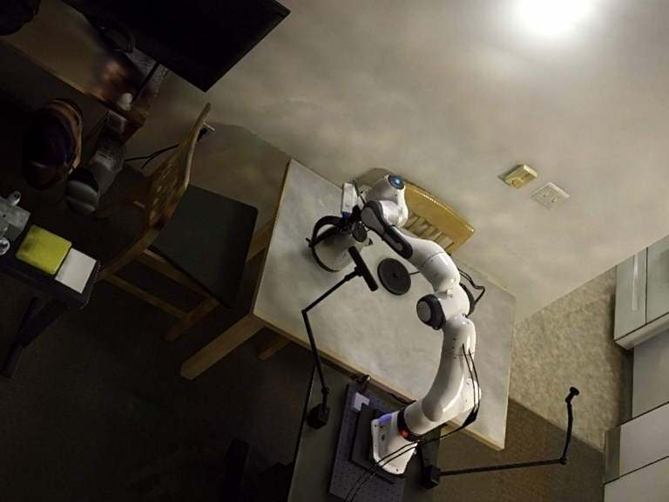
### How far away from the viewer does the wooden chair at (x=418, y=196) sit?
4.96 m

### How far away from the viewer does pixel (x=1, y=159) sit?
4.90 m

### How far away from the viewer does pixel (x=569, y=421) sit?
4.49 m

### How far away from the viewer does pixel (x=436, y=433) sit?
4.62 m

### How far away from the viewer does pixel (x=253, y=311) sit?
4.32 m

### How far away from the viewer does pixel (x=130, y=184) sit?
5.24 m

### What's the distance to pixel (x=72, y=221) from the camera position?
4.97 m

